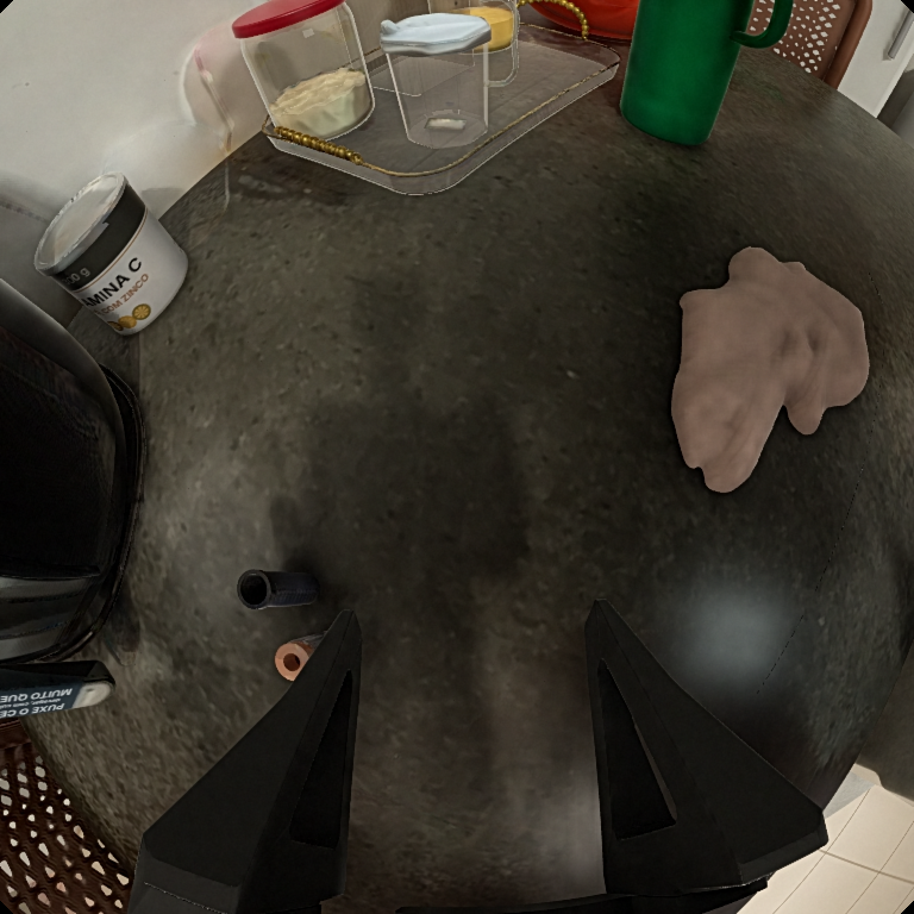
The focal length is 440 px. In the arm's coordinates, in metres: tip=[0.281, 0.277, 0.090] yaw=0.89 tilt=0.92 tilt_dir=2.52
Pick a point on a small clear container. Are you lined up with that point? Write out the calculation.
Small clear container: pixel (443, 113)
Spot straight below the gripper: (483, 598)
Gap right in the image ~ -0.020 m
Gap up in the image ~ 0.341 m
Image right, in the arm's axes = (cos(yaw), sin(yaw)) = (cos(0.89), sin(0.89)) = (0.629, 0.777)
Image up, in the arm's axes = (-sin(yaw), cos(yaw)) = (-0.777, 0.629)
Move = gap right * image right + gap up * image up = -0.020 * (0.629, 0.777) + 0.341 * (-0.777, 0.629) = (-0.278, 0.199) m
Goal = tip + move = (0.281, 0.277) + (-0.278, 0.199) = (0.003, 0.476) m
Length of the move = sqrt((-0.278)**2 + 0.199**2) = 0.342 m
Lined up (within 0.02 m)? 0.342 >= 0.02, so no
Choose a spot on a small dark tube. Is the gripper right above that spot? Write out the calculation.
Small dark tube: pixel (273, 589)
Spot straight below the gripper: (483, 598)
Gap right in the image ~ -0.088 m
Gap up in the image ~ 0.004 m
Image right, in the arm's axes = (cos(yaw), sin(yaw)) = (cos(0.89), sin(0.89)) = (0.629, 0.777)
Image up, in the arm's axes = (-sin(yaw), cos(yaw)) = (-0.777, 0.629)
Move = gap right * image right + gap up * image up = -0.088 * (0.629, 0.777) + 0.004 * (-0.777, 0.629) = (-0.058, -0.066) m
Goal = tip + move = (0.281, 0.277) + (-0.058, -0.066) = (0.223, 0.211) m
Length of the move = sqrt((-0.058)**2 + (-0.066)**2) = 0.088 m
Lined up (within 0.02 m)? 0.088 >= 0.02, so no
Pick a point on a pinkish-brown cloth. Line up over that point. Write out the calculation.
Pinkish-brown cloth: pixel (777, 320)
Spot straight below the gripper: (483, 598)
Gap right in the image ~ 0.196 m
Gap up in the image ~ 0.155 m
Image right, in the arm's axes = (cos(yaw), sin(yaw)) = (cos(0.89), sin(0.89)) = (0.629, 0.777)
Image up, in the arm's axes = (-sin(yaw), cos(yaw)) = (-0.777, 0.629)
Move = gap right * image right + gap up * image up = 0.196 * (0.629, 0.777) + 0.155 * (-0.777, 0.629) = (0.003, 0.250) m
Goal = tip + move = (0.281, 0.277) + (0.003, 0.250) = (0.284, 0.527) m
Length of the move = sqrt(0.003**2 + 0.250**2) = 0.250 m
Lined up before moving (within 0.02 m)? 0.250 >= 0.02, so no
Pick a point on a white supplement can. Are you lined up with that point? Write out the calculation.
White supplement can: pixel (146, 282)
Spot straight below the gripper: (483, 598)
Gap right in the image ~ -0.249 m
Gap up in the image ~ 0.212 m
Image right, in the arm's axes = (cos(yaw), sin(yaw)) = (cos(0.89), sin(0.89)) = (0.629, 0.777)
Image up, in the arm's axes = (-sin(yaw), cos(yaw)) = (-0.777, 0.629)
Move = gap right * image right + gap up * image up = -0.249 * (0.629, 0.777) + 0.212 * (-0.777, 0.629) = (-0.321, -0.060) m
Goal = tip + move = (0.281, 0.277) + (-0.321, -0.060) = (-0.040, 0.217) m
Length of the move = sqrt((-0.321)**2 + (-0.060)**2) = 0.327 m
Lined up (within 0.02 m)? 0.327 >= 0.02, so no
